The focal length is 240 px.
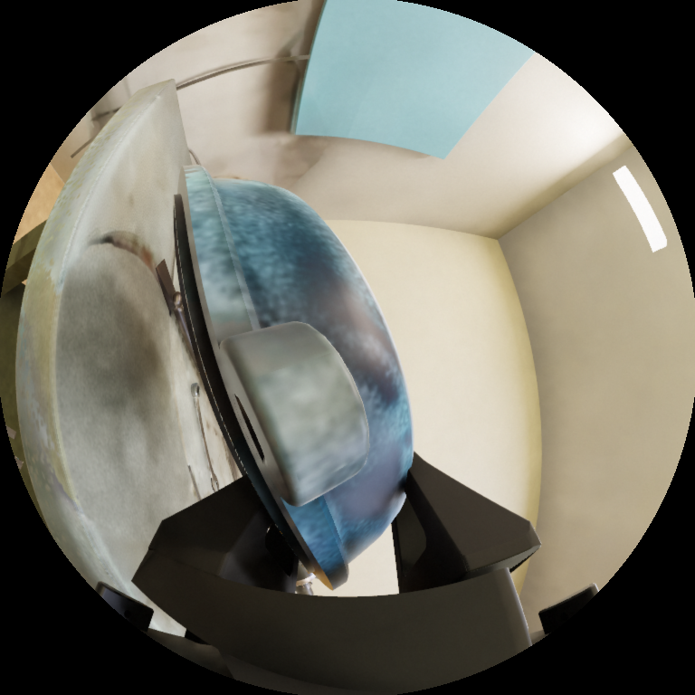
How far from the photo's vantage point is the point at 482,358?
1.46 m

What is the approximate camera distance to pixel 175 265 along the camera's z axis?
0.26 m

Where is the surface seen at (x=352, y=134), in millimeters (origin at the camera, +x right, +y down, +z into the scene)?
(20, -838, 690)

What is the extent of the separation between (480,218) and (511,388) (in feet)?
4.27

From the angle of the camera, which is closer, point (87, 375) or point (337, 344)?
point (337, 344)

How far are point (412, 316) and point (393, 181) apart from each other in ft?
2.54

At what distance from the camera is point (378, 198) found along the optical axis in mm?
1196

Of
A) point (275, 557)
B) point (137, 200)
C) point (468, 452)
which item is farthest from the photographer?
point (468, 452)

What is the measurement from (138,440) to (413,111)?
114.9cm

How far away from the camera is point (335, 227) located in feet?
4.39

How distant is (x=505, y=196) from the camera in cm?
116.5

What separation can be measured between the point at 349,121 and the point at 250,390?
1.04 metres

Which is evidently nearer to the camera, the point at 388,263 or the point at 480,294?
the point at 388,263

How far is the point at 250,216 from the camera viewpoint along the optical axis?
4.7 centimetres

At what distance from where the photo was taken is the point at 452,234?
1.61 m

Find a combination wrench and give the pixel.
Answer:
(194,388)

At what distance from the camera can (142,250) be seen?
0.17 m

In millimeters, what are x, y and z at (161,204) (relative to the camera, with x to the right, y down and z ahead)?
(-229, -177, 198)
